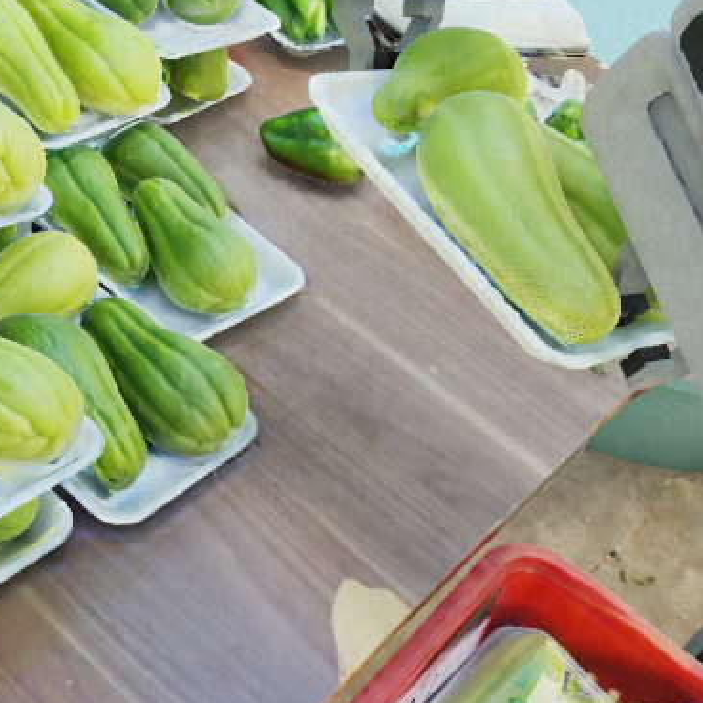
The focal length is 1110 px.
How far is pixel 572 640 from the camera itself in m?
0.785

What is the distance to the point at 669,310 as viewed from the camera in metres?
0.492

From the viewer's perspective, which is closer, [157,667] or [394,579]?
[157,667]

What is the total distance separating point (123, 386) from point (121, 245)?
130mm

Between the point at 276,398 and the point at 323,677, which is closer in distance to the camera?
the point at 323,677

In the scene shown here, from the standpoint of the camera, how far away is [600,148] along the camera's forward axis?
51.8 centimetres

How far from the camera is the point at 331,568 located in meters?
0.665

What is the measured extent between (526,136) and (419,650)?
0.333m

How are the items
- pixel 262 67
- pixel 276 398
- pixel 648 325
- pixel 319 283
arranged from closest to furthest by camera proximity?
pixel 648 325 → pixel 276 398 → pixel 319 283 → pixel 262 67

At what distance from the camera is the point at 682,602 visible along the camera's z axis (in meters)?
1.880

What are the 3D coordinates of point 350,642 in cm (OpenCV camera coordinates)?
(0.0, 16.7, 63.0)

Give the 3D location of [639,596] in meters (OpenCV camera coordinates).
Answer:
(0.480, 0.411, 1.868)

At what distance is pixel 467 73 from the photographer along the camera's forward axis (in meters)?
0.583

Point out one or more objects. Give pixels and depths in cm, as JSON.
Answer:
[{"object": "light green chayote", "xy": [478, 144], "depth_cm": 52.6}]

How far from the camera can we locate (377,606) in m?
0.654

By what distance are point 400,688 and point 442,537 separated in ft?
0.323

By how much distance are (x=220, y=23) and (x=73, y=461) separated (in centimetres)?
49.5

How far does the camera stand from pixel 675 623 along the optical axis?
1.842m
